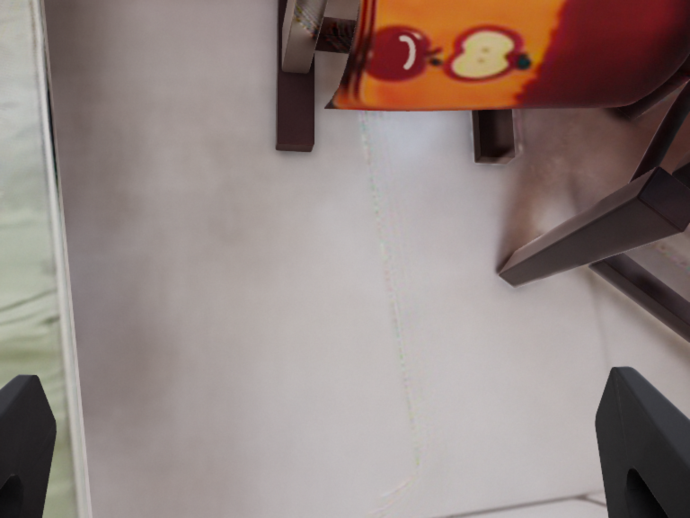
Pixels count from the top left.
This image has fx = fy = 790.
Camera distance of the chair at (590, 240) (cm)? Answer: Maybe 77.1cm.
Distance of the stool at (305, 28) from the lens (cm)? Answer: I'd estimate 90.1cm.
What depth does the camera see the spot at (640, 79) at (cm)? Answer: 74.9cm.
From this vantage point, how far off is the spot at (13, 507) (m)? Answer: 0.117m from the camera.
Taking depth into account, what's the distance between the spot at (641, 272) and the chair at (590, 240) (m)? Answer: Estimated: 0.101m.
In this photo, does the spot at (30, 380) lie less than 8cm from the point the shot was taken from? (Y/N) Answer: N
